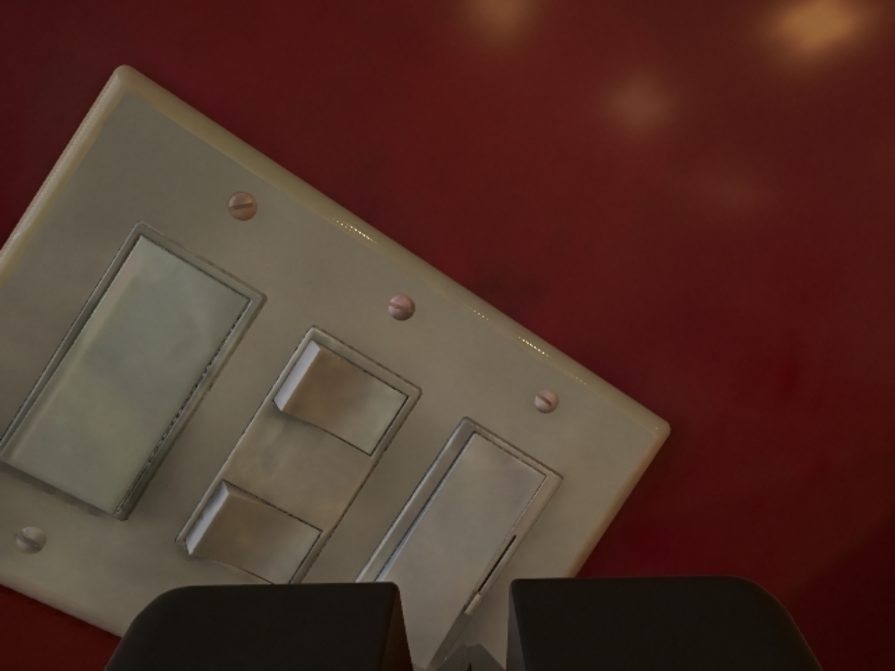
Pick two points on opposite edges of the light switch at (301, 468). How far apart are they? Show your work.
True span ≈ 3.3 cm
Opposite edges: (243, 432), (352, 501)
Span in pixels = √((352 − 243)² + (501 − 432)²) = 129 px
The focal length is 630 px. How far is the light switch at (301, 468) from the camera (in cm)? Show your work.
Depth = focal length × true span ÷ span in pixels = 630 × 3.3 ÷ 129 = 16.1 cm
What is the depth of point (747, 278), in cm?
18.6
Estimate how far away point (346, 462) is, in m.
0.16
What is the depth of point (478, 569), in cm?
17.2
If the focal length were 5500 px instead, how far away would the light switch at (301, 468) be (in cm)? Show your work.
Depth = focal length × true span ÷ span in pixels = 5500 × 3.3 ÷ 129 = 140.7 cm
